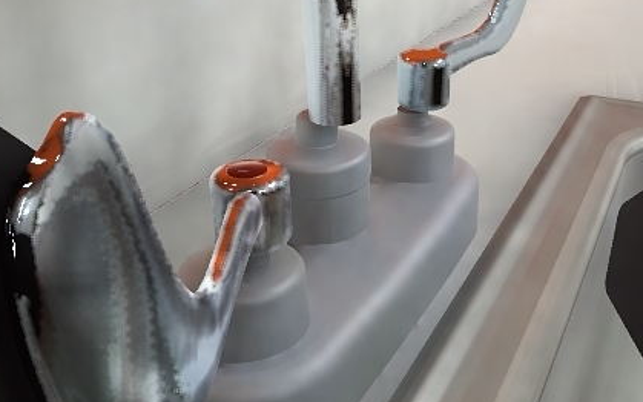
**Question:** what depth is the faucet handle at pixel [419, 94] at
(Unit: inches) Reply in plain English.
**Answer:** The depth is 9.3 in.

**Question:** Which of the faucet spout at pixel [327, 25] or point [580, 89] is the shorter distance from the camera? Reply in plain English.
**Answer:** The faucet spout at pixel [327, 25] is closer to the camera.

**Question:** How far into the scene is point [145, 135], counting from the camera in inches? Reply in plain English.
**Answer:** Roughly 10.8 in from the viewpoint.

